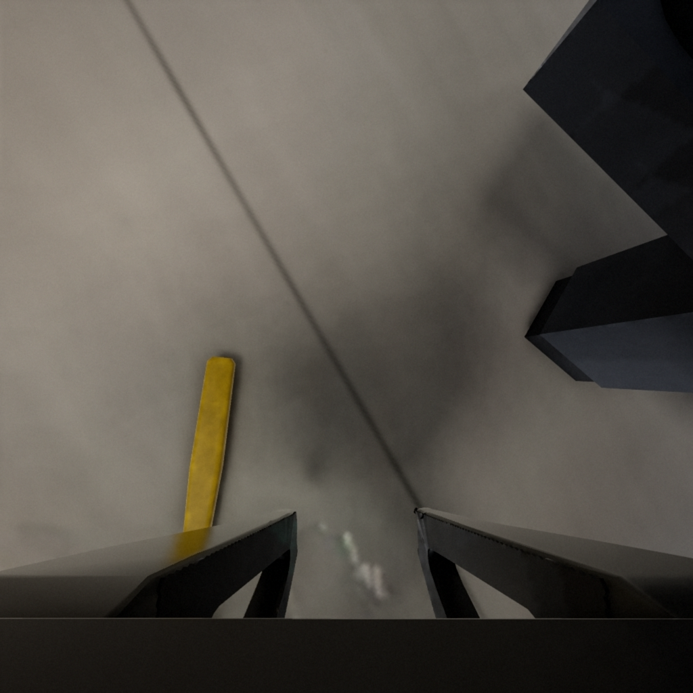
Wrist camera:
The yellow handled wire brush at 213,445 appears at a camera distance of 100 mm.
Point 343,686 is at a depth of 15 mm.
From the viewpoint of this photo, point 637,375 is 114 mm away.
In the depth comparison of point 614,132 and point 650,313, the closer one is point 614,132.
